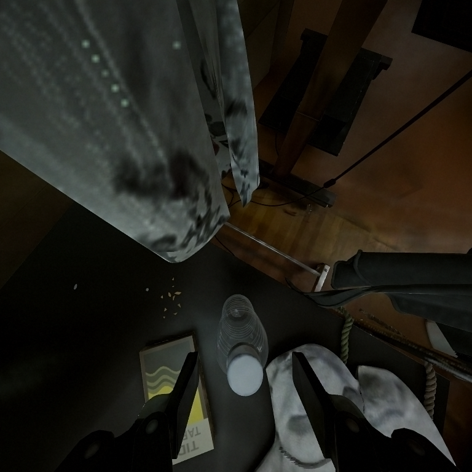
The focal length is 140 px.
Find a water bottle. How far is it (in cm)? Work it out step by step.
Position in the image: (234, 321)
Edges: (215, 336), (264, 329)
Span in pixels = sqrt((264 - 215)^2 + (336 - 329)^2) = 49 px
Actual span ≈ 5.5 cm
Depth = focal length * actual span / span in pixels = 140 * 5.5 / 49 = 15.7 cm
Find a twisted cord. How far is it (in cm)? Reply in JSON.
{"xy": [343, 352], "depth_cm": 28.5}
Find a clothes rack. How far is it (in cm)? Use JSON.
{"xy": [451, 364], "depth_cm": 21.7}
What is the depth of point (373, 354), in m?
0.294
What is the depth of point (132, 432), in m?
0.061
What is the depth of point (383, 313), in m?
0.735
